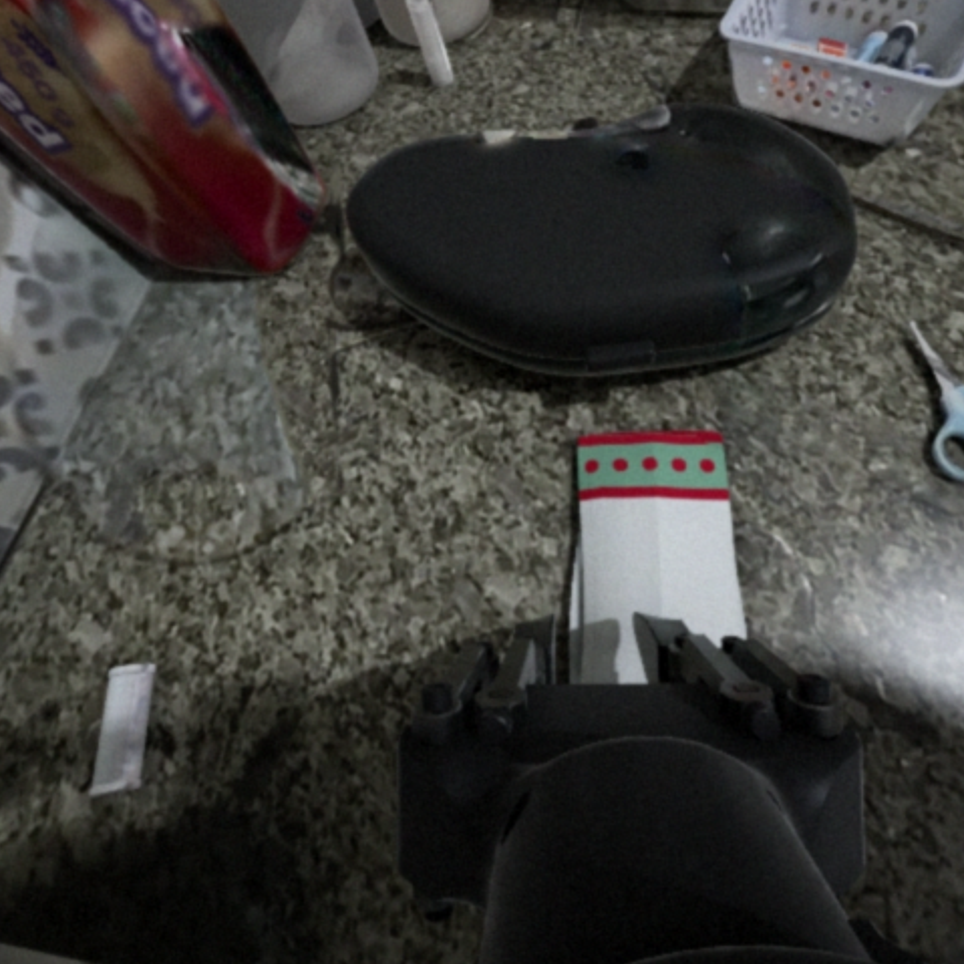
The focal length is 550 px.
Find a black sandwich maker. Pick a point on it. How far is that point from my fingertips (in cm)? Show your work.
Where the fingertips would meet: pixel (594, 622), depth ≈ 22.5 cm
Black sandwich maker: pixel (687, 276), depth ≈ 25.2 cm
Forward = object depth - fingertip depth = 25.2 - 22.5 = 2.7 cm
Right of the fingertips ≈ 4.5 cm
Down from the fingertips ≈ -15.0 cm
Total distance = √(forward² + right² + down²) = √(2.7² + 4.5² + (-15.0)²) = 15.9 cm
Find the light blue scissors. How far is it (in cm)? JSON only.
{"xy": [954, 405], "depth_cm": 27.8}
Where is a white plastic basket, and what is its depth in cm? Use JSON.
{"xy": [950, 45], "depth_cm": 37.3}
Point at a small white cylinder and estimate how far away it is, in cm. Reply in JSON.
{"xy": [423, 27], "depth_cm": 40.3}
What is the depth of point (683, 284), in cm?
25.1
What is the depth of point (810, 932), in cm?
5.3
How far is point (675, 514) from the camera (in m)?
0.26
